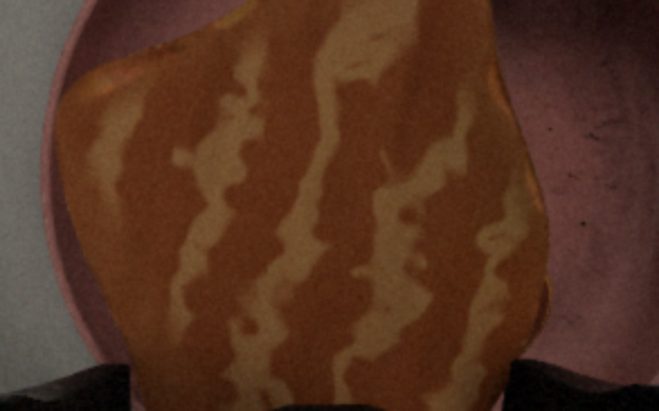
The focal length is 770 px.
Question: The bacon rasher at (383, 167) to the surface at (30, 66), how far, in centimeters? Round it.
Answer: Best guess: 14 centimeters.

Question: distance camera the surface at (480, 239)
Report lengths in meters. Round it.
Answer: About 0.18 meters from the camera.

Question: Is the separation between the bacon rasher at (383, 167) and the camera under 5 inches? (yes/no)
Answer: no

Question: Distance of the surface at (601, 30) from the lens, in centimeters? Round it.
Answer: Somewhere near 25 centimeters.

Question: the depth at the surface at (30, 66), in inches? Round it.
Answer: About 10 inches from the camera.

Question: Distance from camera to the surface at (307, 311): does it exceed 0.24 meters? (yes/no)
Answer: no

